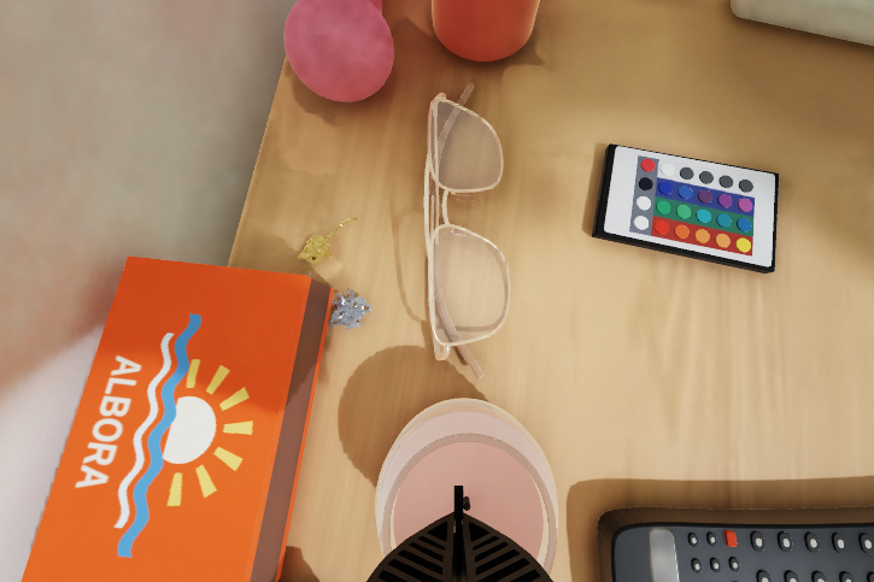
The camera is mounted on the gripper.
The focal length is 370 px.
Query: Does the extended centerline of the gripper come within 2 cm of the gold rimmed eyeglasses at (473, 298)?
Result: no
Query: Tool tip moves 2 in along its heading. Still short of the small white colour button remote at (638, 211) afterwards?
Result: yes
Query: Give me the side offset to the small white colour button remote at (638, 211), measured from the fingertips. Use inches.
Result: right by 3.8 in
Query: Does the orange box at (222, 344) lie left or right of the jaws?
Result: left
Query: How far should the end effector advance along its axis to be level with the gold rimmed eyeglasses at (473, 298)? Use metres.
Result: 0.096 m
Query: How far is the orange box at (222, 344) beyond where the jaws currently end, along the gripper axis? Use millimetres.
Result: 63 mm
